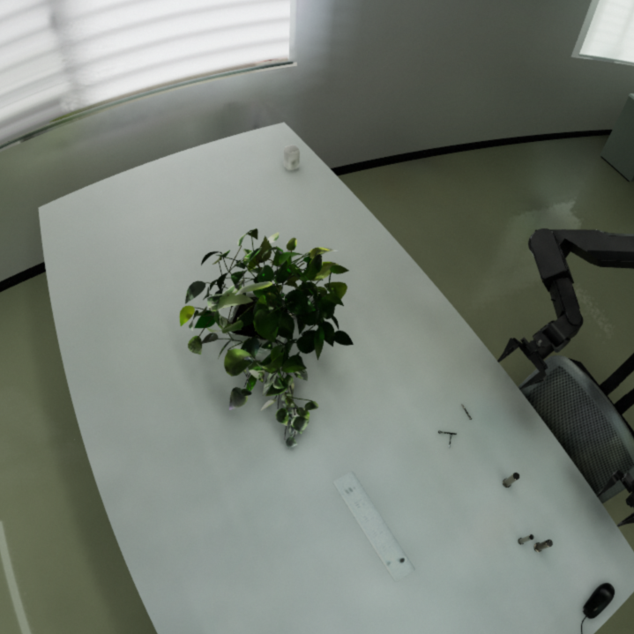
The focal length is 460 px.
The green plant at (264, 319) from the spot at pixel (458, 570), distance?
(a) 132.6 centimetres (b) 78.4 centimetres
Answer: b
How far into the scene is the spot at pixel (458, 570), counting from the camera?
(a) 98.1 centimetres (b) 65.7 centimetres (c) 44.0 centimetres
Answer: a
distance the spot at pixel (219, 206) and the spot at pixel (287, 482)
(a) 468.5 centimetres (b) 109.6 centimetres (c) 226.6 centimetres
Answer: b
